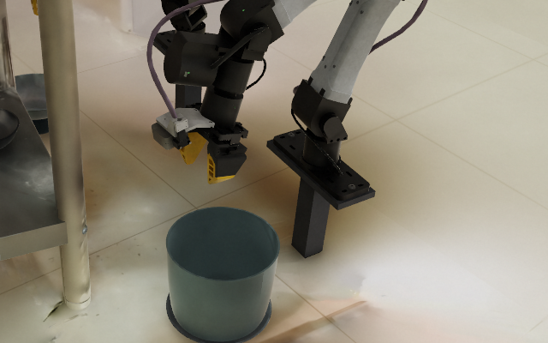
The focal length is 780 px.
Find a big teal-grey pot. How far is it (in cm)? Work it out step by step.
Pixel: (228, 291)
Edge pixels: (167, 273), (274, 273)
Span in the image = 274 - 167 = 107 px
Actual span ≈ 16.5 cm
Distance = focal length · actual span / span in the image = 780 · 16.5 / 107 = 120.3 cm
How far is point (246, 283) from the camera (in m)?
1.158
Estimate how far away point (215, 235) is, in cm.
131.5
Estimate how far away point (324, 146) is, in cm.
129.1
